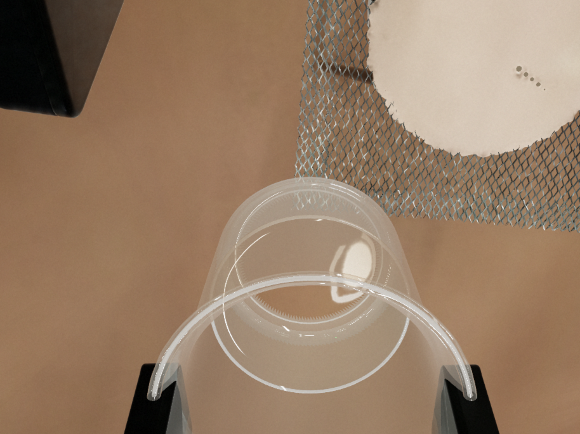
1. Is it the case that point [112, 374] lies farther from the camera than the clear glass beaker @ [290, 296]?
yep
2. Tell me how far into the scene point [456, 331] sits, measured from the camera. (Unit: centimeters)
40.2 centimeters
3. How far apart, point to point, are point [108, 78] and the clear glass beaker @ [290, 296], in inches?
9.3 inches
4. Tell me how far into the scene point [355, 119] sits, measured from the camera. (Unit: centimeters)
35.2 centimeters
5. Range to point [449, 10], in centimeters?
20.7 centimeters
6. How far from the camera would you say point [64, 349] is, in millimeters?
417 millimeters
